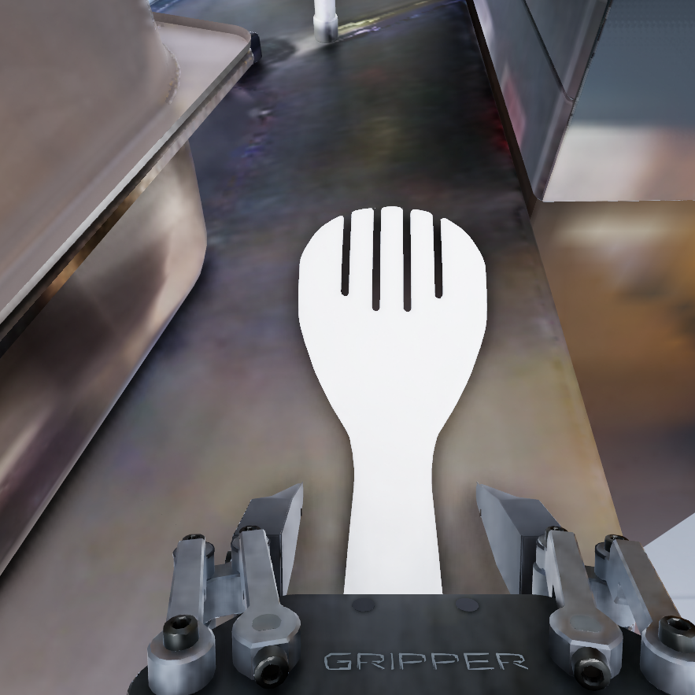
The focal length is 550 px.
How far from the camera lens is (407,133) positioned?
34.6 centimetres

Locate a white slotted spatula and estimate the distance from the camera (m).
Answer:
(388, 427), 0.220 m

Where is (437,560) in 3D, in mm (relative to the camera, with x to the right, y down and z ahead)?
(31, 73, 188)

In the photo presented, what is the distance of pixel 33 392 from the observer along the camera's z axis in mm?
170

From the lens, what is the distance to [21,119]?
14.1 centimetres

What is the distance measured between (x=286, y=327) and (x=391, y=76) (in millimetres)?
232

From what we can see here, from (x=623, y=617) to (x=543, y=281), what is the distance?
0.586ft

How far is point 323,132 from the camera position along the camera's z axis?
1.142 feet

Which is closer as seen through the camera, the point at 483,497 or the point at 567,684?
the point at 567,684

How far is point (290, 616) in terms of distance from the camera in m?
0.092

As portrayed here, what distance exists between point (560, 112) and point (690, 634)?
250mm

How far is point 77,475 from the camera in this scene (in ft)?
0.711

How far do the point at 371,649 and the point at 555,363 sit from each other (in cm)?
18.0

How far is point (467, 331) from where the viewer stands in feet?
0.808

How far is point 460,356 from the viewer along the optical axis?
0.240 m

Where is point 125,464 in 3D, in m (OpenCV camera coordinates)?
(-0.088, 0.046, 0.219)

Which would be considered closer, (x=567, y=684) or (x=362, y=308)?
(x=567, y=684)
